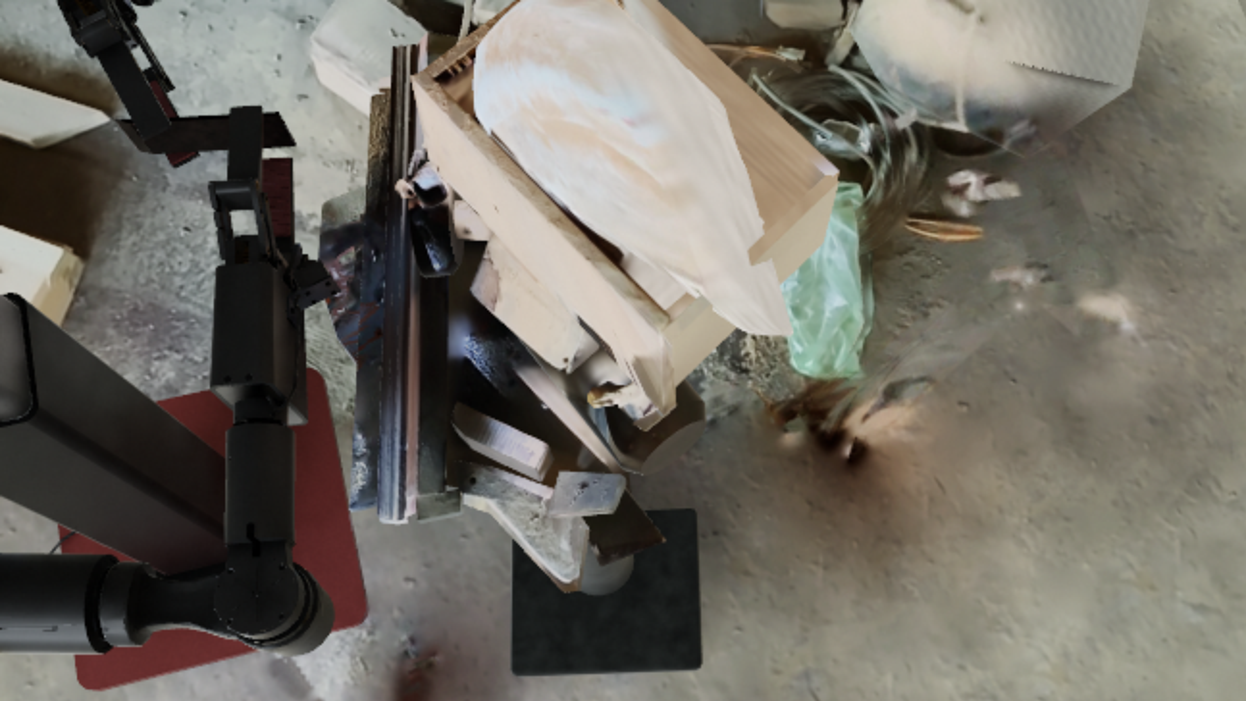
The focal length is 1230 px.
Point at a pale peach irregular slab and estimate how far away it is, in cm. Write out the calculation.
Position in the image: (582, 72)
Endpoints: (502, 15), (781, 294)
Apparent span = sqrt((781 - 502)^2 + (294 - 15)^2) = 395 px
Actual span: about 26.8 cm
Depth = focal length * actual span / apparent span = 1230 * 26.8 / 395 = 83.5 cm
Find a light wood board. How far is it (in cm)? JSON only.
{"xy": [52, 120], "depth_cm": 226.8}
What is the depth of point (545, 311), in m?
0.978
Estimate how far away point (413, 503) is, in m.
1.022
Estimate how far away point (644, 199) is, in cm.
83.9
